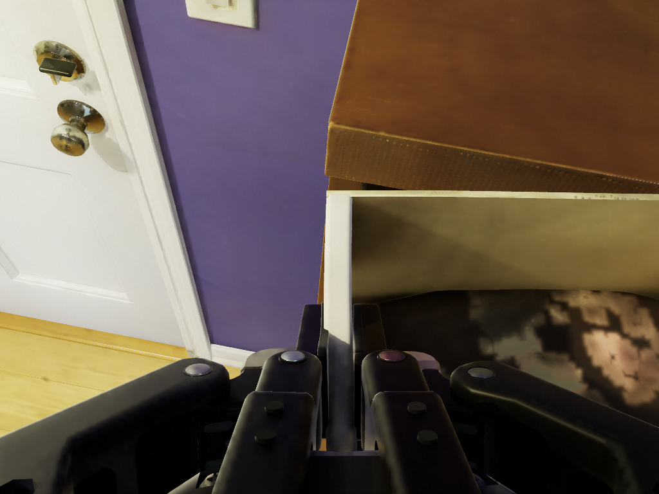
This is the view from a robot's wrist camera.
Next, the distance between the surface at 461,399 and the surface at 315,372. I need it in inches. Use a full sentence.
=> The distance separating the surface at 461,399 and the surface at 315,372 is roughly 1.1 inches.
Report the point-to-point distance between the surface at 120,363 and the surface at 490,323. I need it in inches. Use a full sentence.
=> The segment joining the surface at 120,363 and the surface at 490,323 has a length of 65.0 inches.
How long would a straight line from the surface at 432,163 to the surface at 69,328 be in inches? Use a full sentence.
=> Taking depth into account, the surface at 432,163 and the surface at 69,328 are 66.1 inches apart.
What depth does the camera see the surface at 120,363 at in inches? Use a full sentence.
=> The camera is separated from the surface at 120,363 by 68.8 inches.
